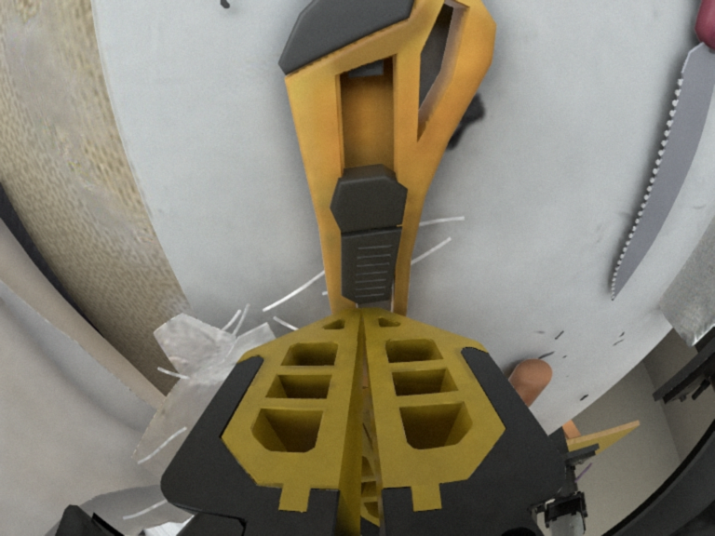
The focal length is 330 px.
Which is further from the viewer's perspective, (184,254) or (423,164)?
(184,254)

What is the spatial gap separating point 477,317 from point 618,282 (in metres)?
0.06

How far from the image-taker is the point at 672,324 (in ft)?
0.34

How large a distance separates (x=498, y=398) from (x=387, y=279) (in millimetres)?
43

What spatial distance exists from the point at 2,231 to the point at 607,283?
28.0 cm

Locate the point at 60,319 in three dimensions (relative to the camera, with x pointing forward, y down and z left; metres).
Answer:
(0.117, 0.026, 0.151)

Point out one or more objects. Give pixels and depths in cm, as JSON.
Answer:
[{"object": "red handled serrated knife", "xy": [693, 127], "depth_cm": 5.3}, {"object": "yellow utility knife", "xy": [365, 213], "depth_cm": 6.9}]

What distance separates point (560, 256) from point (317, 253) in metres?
0.08

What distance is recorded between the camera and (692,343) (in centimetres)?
9.1

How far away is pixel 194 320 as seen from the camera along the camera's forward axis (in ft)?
0.28

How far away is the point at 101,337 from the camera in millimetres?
158

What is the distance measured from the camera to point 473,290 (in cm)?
10.7

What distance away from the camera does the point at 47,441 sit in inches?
2.48

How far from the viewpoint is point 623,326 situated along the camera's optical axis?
0.13m

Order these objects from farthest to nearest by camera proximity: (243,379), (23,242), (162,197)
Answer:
(23,242)
(162,197)
(243,379)

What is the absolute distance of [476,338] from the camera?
0.420ft

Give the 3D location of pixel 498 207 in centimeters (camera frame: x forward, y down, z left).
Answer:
(8.4, -1.7, -3.9)
